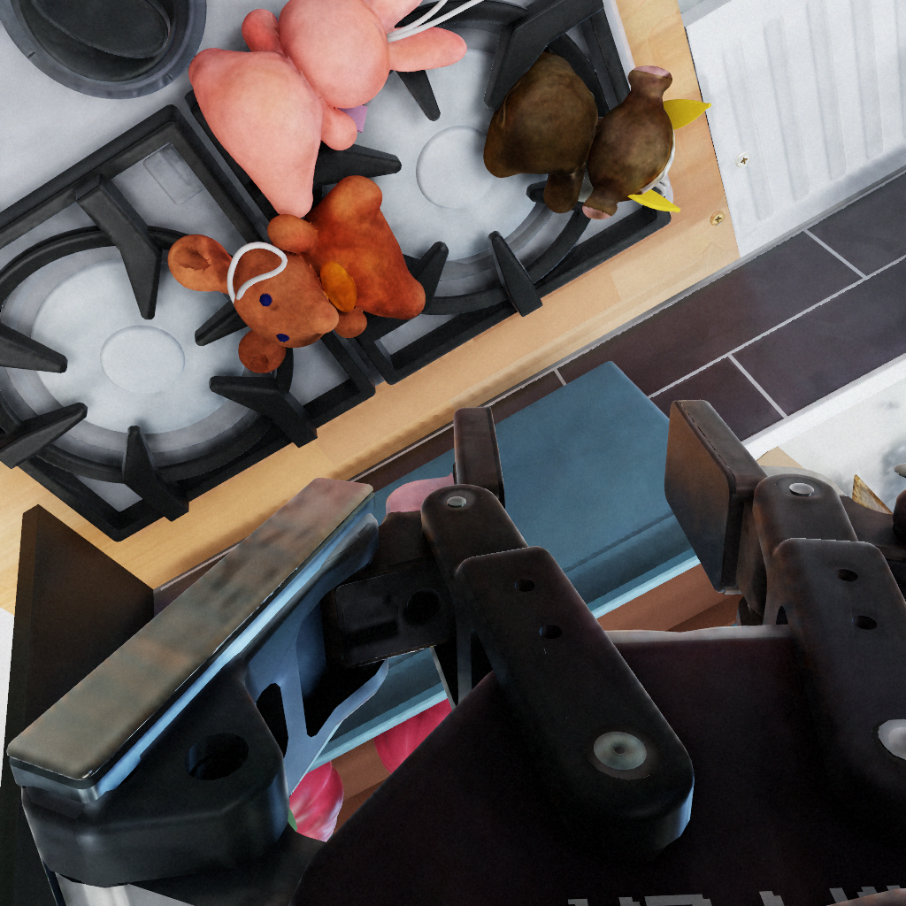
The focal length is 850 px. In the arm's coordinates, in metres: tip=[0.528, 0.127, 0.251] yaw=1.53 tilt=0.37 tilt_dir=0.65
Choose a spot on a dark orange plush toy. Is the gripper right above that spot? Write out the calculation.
Dark orange plush toy: pixel (362, 268)
Going straight down, the gripper lands at: (390, 130)
Offset right in the image ≈ -0.021 m
Offset up in the image ≈ -0.030 m
Image right, in the arm's axes = (cos(yaw), sin(yaw)) = (cos(1.53), sin(1.53)) = (0.041, 0.999)
Image up, in the arm's axes = (-sin(yaw), cos(yaw)) = (-0.999, 0.041)
Move = offset right × image right + offset up × image up = -0.021 × (0.041, 0.999) + (-0.030) × (-0.999, 0.041) = (0.029, -0.022) m
Goal = tip + move = (0.528, 0.127) + (0.029, -0.022) = (0.557, 0.105) m
Length of the move = √(0.029² + (-0.022)²) = 0.036 m
Lined up (within 0.02 m)? 0.036 ≥ 0.02, so no
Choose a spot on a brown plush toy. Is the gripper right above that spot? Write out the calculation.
Brown plush toy: pixel (638, 142)
Going straight down, the gripper lands at: (390, 130)
Offset right in the image ≈ 0.072 m
Offset up in the image ≈ 0.005 m
Image right, in the arm's axes = (cos(yaw), sin(yaw)) = (cos(1.53), sin(1.53)) = (0.041, 0.999)
Image up, in the arm's axes = (-sin(yaw), cos(yaw)) = (-0.999, 0.041)
Move = offset right × image right + offset up × image up = 0.072 × (0.041, 0.999) + 0.005 × (-0.999, 0.041) = (-0.002, 0.072) m
Goal = tip + move = (0.528, 0.127) + (-0.002, 0.072) = (0.526, 0.199) m
Length of the move = √((-0.002)² + 0.072²) = 0.072 m
Lined up (within 0.02 m)? 0.072 ≥ 0.02, so no
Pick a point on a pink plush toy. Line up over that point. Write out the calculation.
Pink plush toy: pixel (318, 80)
Going straight down, the gripper lands at: (390, 130)
Offset right in the image ≈ -0.027 m
Offset up in the image ≈ 0.030 m
Image right, in the arm's axes = (cos(yaw), sin(yaw)) = (cos(1.53), sin(1.53)) = (0.041, 0.999)
Image up, in the arm's axes = (-sin(yaw), cos(yaw)) = (-0.999, 0.041)
Move = offset right × image right + offset up × image up = -0.027 × (0.041, 0.999) + 0.030 × (-0.999, 0.041) = (-0.031, -0.026) m
Goal = tip + move = (0.528, 0.127) + (-0.031, -0.026) = (0.497, 0.101) m
Length of the move = √((-0.031)² + (-0.026)²) = 0.040 m
Lined up before the move (within 0.02 m)? 0.040 ≥ 0.02, so no
